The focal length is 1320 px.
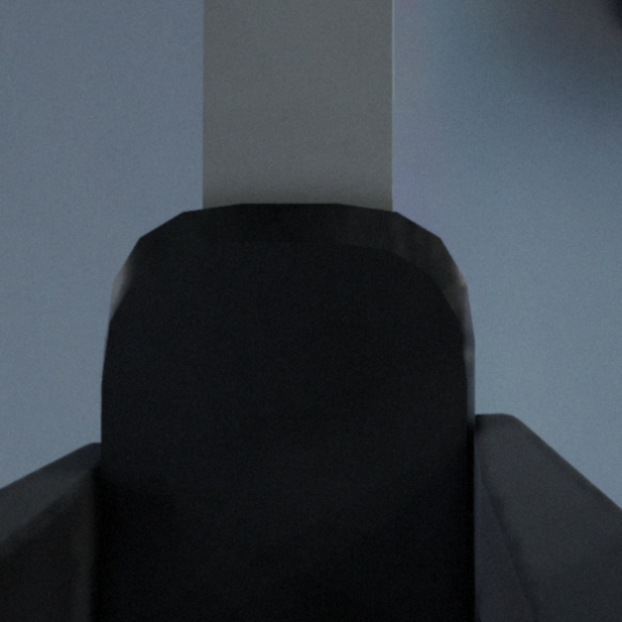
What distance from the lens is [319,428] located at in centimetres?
8.2

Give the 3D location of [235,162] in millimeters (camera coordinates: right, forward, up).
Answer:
(-5, 92, 10)

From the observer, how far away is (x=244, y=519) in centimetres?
8.2

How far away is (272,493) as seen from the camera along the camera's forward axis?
82mm

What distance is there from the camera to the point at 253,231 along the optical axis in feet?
0.278

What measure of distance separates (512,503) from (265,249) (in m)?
0.027

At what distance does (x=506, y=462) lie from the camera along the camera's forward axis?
73 mm

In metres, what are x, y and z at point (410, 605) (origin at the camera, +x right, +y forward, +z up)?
(0.006, 0.080, -0.018)

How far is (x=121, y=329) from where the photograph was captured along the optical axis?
8.4 centimetres

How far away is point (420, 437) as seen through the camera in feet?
0.268

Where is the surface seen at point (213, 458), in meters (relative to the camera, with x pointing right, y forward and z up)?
(-0.006, 0.083, -0.009)

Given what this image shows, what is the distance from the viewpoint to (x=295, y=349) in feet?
0.272

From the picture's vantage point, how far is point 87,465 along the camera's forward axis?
85mm
